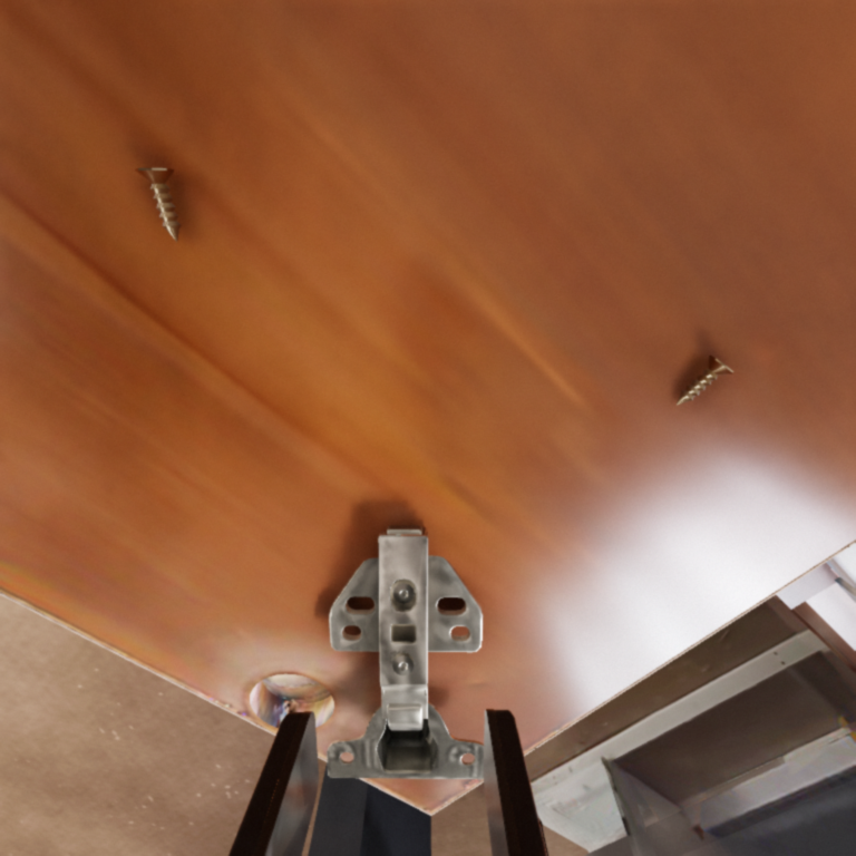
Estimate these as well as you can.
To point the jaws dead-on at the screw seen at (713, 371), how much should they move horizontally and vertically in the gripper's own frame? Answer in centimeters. I'd say 8.8 centimetres to the right and 8.4 centimetres up.
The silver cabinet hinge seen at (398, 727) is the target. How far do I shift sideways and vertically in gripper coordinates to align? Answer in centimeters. The sideways and vertical offset from the gripper's axis to the silver cabinet hinge seen at (398, 727) is 0.4 centimetres to the left and 4.2 centimetres down.
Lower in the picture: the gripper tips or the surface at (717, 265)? The gripper tips are lower in the picture.
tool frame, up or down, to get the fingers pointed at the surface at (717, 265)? In the gripper's frame, pointing straight at the surface at (717, 265) requires the gripper to move up.
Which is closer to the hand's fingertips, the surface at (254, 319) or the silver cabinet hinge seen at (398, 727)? closer: the silver cabinet hinge seen at (398, 727)
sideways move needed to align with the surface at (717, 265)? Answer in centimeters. 8.4 centimetres to the right, roughly.
